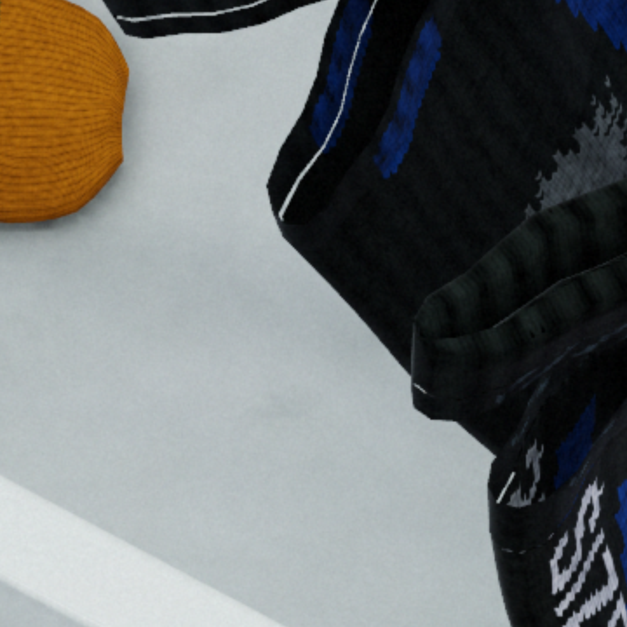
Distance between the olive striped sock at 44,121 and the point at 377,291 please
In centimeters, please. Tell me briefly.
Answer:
About 33.2 centimeters, straight-line.
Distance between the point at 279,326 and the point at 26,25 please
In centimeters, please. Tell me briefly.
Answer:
About 9.3 centimeters, straight-line.
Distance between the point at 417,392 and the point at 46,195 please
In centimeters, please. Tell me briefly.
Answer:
About 37.6 centimeters, straight-line.
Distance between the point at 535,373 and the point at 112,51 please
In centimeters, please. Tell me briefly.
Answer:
About 39.3 centimeters, straight-line.
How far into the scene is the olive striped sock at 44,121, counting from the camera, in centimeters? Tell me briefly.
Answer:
It's about 84.6 centimeters away.
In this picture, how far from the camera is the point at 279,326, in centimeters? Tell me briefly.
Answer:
Depth: 82.9 centimeters.
